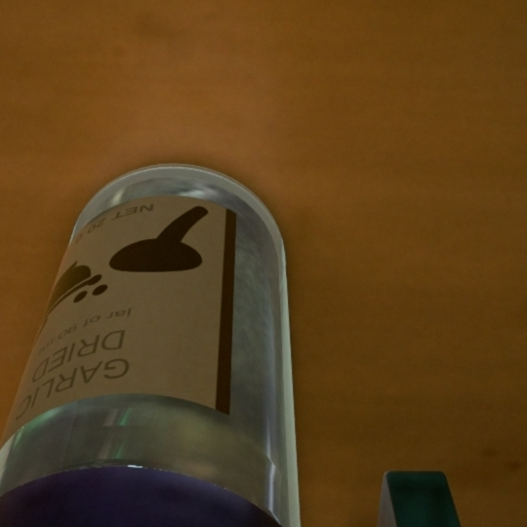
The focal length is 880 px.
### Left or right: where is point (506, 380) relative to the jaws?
Right

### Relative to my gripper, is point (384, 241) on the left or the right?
Right

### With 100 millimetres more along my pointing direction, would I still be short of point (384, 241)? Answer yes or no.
No

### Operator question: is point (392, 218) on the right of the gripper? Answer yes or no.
Yes

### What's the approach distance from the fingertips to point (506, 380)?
6.8 centimetres

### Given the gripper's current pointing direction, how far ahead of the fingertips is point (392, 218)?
6.9 centimetres

